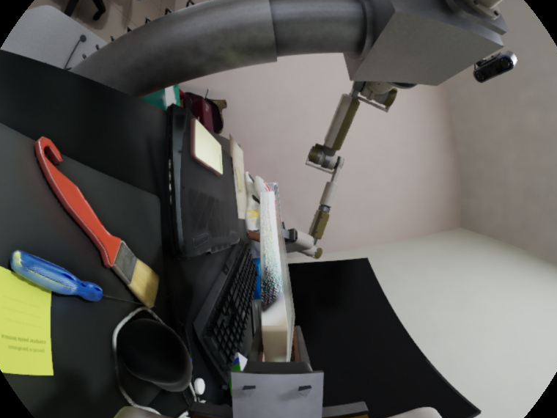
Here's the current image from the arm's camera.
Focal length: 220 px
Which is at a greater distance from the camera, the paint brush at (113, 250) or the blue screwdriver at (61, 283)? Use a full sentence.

Measured from the camera, the farther of the paint brush at (113, 250) and the blue screwdriver at (61, 283) is the paint brush.

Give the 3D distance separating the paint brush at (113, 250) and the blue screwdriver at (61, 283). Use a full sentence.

The estimated distance from the blue screwdriver at (61, 283) to the paint brush at (113, 250) is 7.2 cm.

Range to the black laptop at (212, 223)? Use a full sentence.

The range from the camera to the black laptop at (212, 223) is 41.8 cm.

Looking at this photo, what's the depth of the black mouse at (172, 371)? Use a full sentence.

The z-distance from the camera to the black mouse at (172, 371) is 15.4 cm.

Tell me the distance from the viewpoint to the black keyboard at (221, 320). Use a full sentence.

The black keyboard at (221, 320) appears at a camera distance of 36.1 cm.

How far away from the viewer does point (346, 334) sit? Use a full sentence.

Judging by eye, point (346, 334) is 57.2 cm from the camera.

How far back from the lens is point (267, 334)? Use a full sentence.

Along the camera's viewing axis, point (267, 334) is 11.0 cm out.

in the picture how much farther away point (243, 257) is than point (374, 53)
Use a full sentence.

How much farther point (243, 257) is than point (374, 53) from the camera: 28.7 cm.

